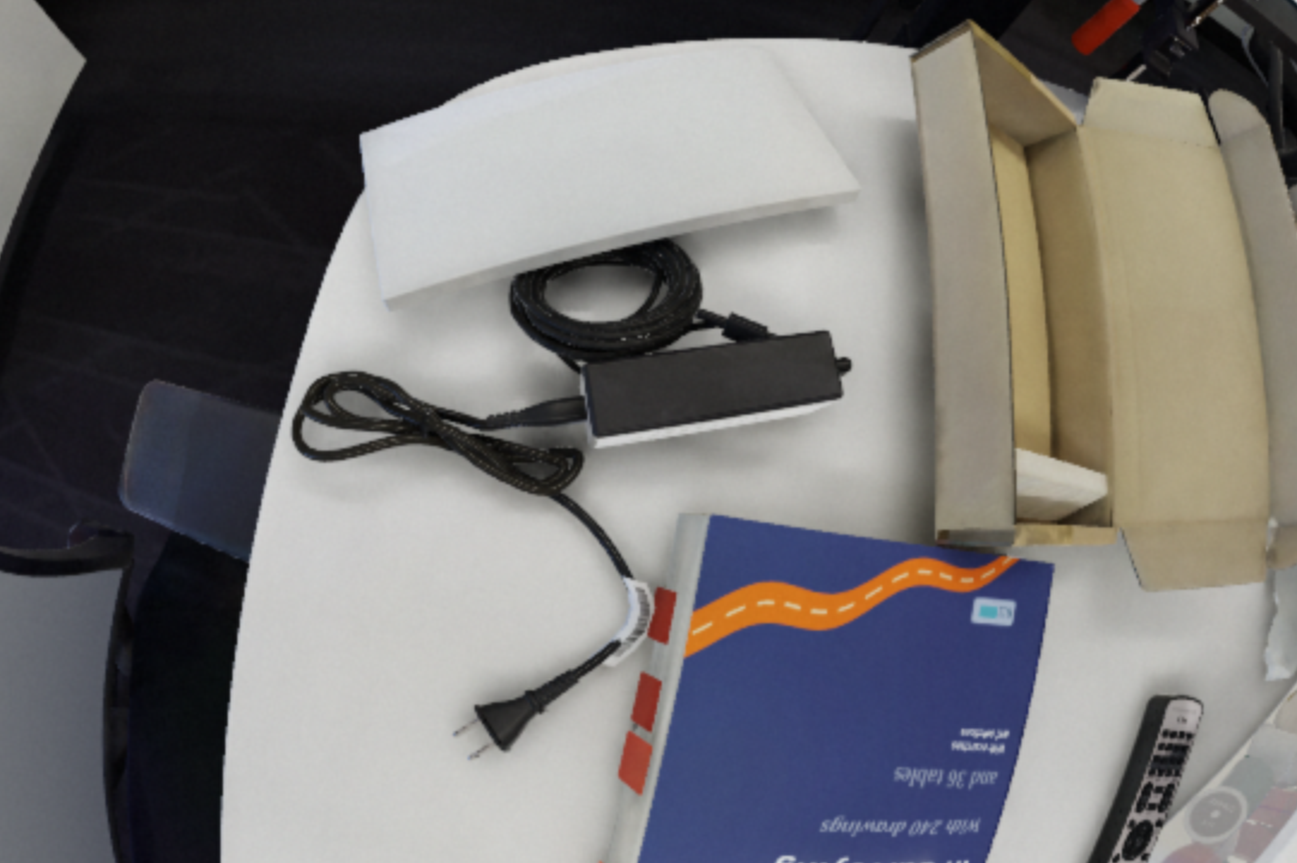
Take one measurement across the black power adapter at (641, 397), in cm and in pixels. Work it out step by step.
Physical size ≈ 15.8 cm
Edge pixels: (486, 420), (851, 368)
Size in pixels = √((851 - 486)² + (420 - 368)²) = 369 px
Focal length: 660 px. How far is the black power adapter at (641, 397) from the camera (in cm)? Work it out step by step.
Depth = focal length × physical size / size in pixels = 660 × 15.8 / 369 = 28.3 cm
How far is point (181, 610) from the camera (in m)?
0.482
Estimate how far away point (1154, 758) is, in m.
0.274
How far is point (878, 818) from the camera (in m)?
0.234
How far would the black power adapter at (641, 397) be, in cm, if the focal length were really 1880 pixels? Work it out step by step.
Depth = focal length × physical size / size in pixels = 1880 × 15.8 / 369 = 80.5 cm
